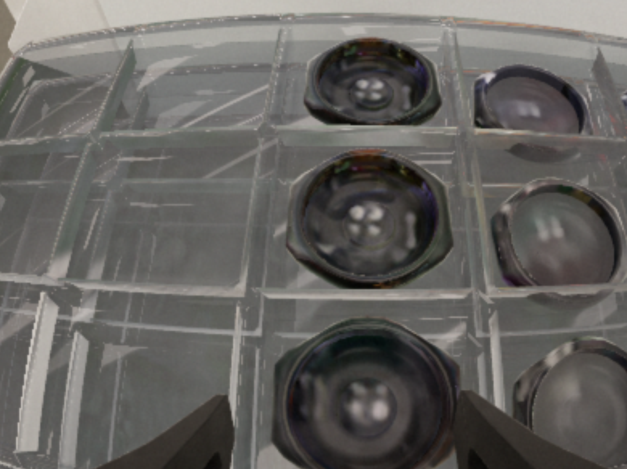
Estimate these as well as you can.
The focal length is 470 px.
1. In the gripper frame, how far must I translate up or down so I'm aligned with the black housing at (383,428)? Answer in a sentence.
In the tool frame, the up-or-down offset from the tool line to the black housing at (383,428) is 0.016 meters down.
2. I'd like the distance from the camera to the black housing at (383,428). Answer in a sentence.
In this image, the depth of the black housing at (383,428) is roughly 0.122 meters.
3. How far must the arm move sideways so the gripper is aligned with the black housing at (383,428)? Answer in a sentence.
The left/right gap between the gripper fingers and the black housing at (383,428) measures 0.011 meters to the right.
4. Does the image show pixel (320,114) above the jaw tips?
Yes.
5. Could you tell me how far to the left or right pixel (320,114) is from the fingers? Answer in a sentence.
To line the gripper up with pixel (320,114), it needs to move 0.008 meters to the left.
